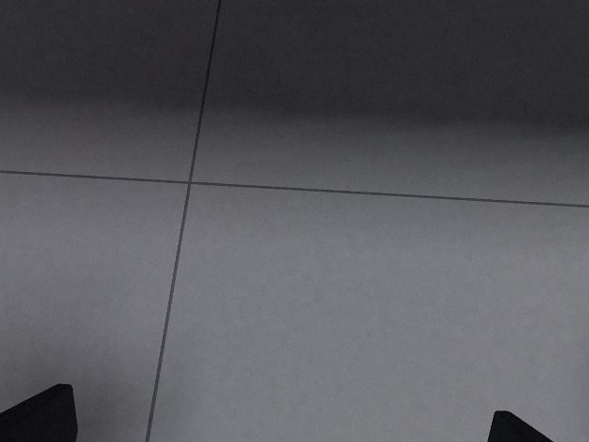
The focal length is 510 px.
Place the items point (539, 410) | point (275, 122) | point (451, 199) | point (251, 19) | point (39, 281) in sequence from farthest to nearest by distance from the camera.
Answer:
point (251, 19), point (275, 122), point (451, 199), point (39, 281), point (539, 410)

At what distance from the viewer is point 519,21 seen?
0.723m

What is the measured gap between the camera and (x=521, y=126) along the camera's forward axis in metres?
0.645

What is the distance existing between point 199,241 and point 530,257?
0.369 m

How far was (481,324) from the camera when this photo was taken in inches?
21.12

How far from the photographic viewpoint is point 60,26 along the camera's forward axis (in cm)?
69.6

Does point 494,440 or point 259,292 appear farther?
point 259,292

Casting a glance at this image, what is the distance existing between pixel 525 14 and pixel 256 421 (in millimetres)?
660

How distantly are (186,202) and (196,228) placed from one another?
3.6 centimetres

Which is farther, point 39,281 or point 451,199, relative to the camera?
point 451,199

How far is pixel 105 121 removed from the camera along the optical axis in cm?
63.1

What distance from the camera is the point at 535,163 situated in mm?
622

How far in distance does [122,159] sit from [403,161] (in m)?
0.339

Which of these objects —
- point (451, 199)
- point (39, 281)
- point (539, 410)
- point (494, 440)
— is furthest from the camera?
point (451, 199)

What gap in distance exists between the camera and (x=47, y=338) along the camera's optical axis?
1.700 ft

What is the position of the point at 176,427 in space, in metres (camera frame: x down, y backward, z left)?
(0.195, -0.487, 0.112)

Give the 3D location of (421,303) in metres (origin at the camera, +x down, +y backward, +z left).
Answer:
(0.087, -0.544, -0.135)

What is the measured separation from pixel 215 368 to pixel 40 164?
1.058ft

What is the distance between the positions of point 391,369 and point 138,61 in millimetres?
500

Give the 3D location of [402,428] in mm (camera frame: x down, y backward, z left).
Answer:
(198, -492, -103)

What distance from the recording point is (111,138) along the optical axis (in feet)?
2.037

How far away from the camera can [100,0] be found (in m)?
0.719

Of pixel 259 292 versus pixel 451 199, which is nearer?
pixel 259 292
